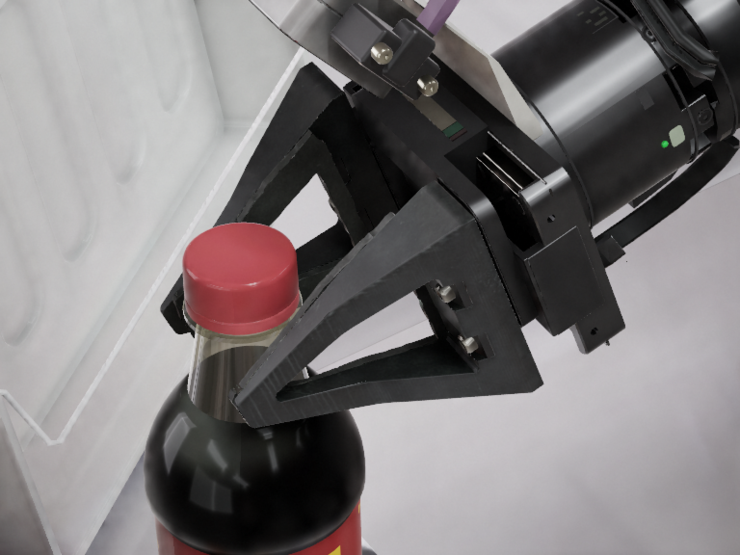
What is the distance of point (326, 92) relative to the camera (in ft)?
1.885

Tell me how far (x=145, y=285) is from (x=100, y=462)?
0.409ft

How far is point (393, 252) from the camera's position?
0.530 m

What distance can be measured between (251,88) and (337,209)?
0.519 m

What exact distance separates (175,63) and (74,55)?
4.51 inches

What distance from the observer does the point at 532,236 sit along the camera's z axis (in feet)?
1.870

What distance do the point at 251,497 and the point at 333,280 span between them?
0.224 ft

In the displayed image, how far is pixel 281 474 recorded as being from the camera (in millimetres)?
564

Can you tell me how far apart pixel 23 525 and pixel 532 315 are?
37.8cm

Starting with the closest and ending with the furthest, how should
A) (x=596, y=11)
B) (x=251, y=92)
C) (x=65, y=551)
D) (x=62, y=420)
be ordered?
1. (x=596, y=11)
2. (x=65, y=551)
3. (x=62, y=420)
4. (x=251, y=92)

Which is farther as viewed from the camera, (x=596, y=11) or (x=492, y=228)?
(x=596, y=11)

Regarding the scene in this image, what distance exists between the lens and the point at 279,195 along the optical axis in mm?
574

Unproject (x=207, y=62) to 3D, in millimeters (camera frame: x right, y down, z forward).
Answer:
(-87, -115, 1094)

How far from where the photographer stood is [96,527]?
2.980 feet

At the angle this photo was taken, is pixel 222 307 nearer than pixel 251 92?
Yes

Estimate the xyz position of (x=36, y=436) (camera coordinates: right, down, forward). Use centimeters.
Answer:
(-15.6, 7.4, 95.7)

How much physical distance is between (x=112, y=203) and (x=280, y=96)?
131mm

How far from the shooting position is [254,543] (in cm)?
56.9

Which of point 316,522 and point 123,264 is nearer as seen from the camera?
point 316,522

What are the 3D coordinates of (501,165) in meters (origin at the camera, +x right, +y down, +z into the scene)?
(0.035, -0.030, 0.540)

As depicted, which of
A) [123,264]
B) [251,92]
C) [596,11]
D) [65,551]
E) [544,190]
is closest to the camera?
[544,190]

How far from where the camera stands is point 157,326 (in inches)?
39.48

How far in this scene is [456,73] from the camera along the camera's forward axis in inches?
22.17
